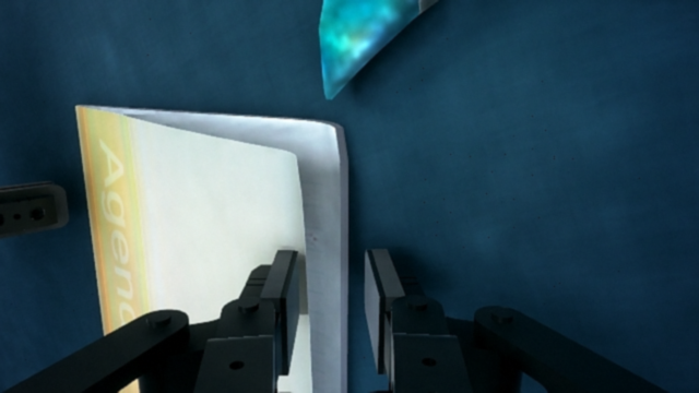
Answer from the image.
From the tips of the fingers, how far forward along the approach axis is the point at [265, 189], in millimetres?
8
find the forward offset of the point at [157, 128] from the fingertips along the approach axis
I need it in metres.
0.044
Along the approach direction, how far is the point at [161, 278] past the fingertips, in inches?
2.1
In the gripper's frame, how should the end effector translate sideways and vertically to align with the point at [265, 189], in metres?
left by 0.021, up by 0.030
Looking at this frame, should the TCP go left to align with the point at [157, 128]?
yes
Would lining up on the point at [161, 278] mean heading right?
no
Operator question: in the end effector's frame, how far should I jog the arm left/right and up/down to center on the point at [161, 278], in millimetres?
left by 74, down by 20
